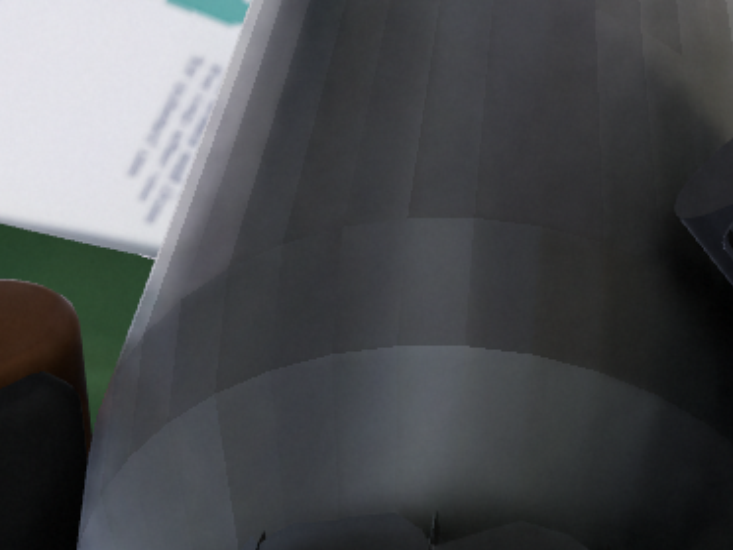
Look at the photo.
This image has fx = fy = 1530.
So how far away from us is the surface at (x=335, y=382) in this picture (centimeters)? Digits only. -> 9.9
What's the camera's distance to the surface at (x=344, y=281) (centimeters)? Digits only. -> 10.5
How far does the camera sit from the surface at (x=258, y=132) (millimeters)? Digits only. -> 129
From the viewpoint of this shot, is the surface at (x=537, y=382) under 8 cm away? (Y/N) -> N.
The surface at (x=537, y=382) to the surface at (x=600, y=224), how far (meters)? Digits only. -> 0.016
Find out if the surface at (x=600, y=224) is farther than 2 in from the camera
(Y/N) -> Y.
